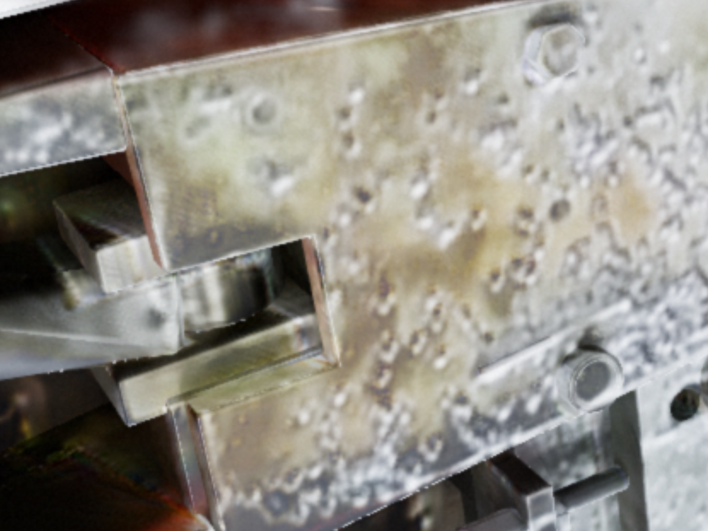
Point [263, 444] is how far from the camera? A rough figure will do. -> 45cm
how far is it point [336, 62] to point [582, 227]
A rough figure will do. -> 11cm
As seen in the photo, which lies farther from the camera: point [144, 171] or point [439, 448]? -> Point [439, 448]
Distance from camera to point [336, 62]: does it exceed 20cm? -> Yes
